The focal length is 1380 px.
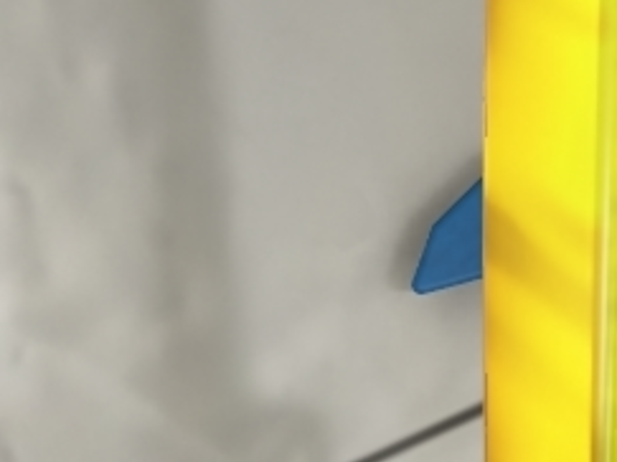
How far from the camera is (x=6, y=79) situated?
221 mm

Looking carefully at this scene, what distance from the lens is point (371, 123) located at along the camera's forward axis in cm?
21.3

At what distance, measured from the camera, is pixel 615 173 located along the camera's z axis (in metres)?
0.118

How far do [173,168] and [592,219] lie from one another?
0.109 meters

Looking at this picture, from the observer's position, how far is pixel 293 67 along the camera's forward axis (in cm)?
21.4

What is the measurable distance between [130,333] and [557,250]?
0.112 meters

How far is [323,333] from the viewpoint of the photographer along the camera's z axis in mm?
216

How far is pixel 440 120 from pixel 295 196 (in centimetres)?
2.5

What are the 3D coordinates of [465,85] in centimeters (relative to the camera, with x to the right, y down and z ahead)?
(2.4, -2.2, 21.0)

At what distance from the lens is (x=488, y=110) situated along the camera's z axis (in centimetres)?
12.5

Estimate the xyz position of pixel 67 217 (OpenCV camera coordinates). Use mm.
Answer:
(-37, -2, 221)

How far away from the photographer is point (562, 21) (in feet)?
0.389

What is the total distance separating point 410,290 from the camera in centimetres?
21.4

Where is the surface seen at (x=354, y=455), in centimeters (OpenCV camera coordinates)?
(0.7, 3.5, 21.7)

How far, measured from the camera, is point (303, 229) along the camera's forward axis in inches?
8.49
